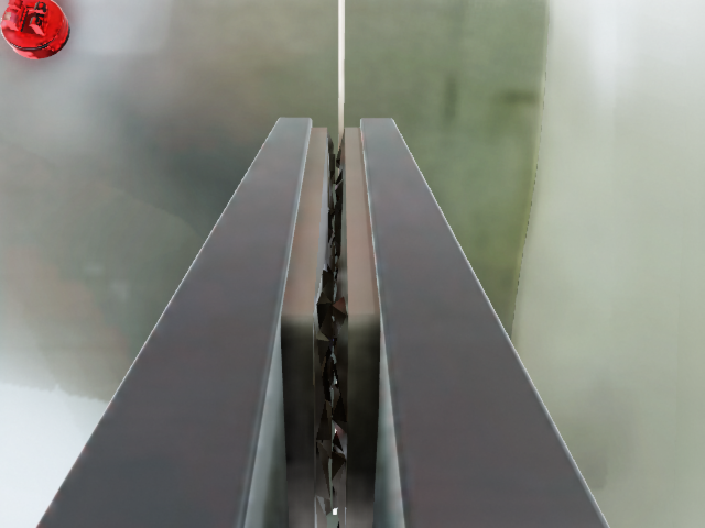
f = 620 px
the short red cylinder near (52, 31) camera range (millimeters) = 130
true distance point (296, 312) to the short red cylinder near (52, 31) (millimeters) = 121
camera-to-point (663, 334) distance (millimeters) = 128
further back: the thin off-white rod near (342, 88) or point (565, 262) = point (565, 262)
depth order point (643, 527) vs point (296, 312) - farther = point (643, 527)
